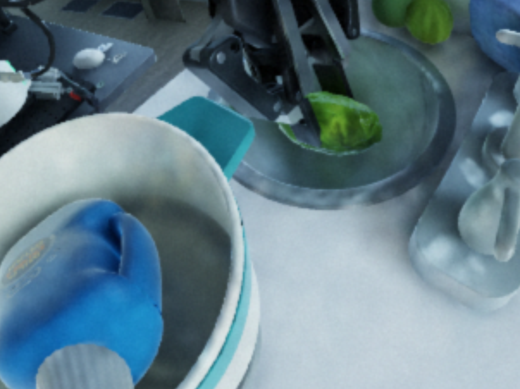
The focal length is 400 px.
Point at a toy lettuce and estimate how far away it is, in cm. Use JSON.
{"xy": [345, 135], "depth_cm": 24.1}
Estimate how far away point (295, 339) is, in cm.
16.4
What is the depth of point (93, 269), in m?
0.103
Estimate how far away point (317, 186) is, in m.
0.281
